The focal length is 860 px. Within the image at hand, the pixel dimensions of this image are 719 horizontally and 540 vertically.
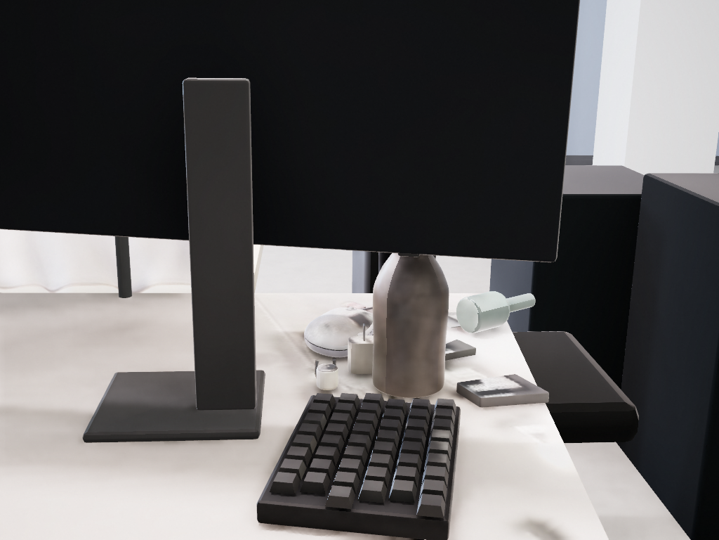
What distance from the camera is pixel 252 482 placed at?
623mm

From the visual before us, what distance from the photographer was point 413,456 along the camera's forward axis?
611mm

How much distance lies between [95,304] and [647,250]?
58.54 inches

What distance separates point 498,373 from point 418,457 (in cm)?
23.7

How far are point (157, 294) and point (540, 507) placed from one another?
602 millimetres

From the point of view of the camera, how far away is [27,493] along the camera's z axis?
60.5cm

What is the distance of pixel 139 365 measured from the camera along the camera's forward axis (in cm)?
83.3

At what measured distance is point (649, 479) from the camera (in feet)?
6.856

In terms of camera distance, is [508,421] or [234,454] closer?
[234,454]

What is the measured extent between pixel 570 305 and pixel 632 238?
23.2 cm

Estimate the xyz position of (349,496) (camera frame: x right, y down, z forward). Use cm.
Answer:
(-0.7, 14.7, 55.9)

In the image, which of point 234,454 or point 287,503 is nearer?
point 287,503

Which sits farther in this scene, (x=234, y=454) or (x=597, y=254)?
(x=597, y=254)

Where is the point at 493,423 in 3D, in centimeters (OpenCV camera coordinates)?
(11.3, 12.9, 72.1)

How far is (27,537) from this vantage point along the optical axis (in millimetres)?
553

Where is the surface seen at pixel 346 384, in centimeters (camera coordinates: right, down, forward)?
(-1.2, 10.7, 79.5)

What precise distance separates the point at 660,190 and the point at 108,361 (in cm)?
153.6

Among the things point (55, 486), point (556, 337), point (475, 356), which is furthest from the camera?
point (556, 337)

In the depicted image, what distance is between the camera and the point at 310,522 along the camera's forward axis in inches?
22.17

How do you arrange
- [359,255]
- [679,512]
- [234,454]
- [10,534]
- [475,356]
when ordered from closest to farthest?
[10,534] < [234,454] < [475,356] < [359,255] < [679,512]

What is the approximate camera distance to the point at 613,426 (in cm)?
139.3

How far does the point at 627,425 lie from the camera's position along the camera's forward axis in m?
1.394

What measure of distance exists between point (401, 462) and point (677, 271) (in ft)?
4.913
